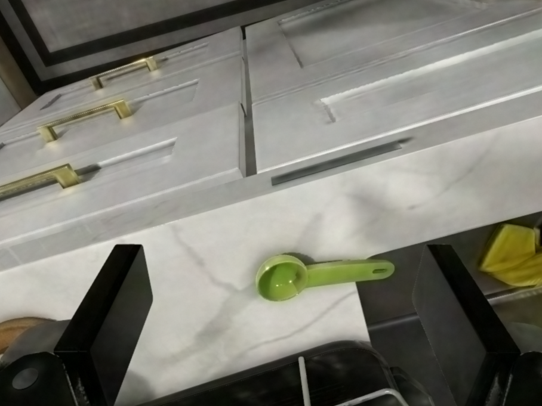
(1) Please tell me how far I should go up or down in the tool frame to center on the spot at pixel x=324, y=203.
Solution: down: 7.3 cm
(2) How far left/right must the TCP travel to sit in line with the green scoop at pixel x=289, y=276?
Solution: right: 1.3 cm
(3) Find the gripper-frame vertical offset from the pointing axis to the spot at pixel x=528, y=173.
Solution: down: 5.3 cm
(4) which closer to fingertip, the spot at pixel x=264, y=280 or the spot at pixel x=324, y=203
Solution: the spot at pixel x=324, y=203
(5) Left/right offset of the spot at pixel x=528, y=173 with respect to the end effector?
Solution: right: 18.7 cm
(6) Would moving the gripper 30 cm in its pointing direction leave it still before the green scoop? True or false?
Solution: false
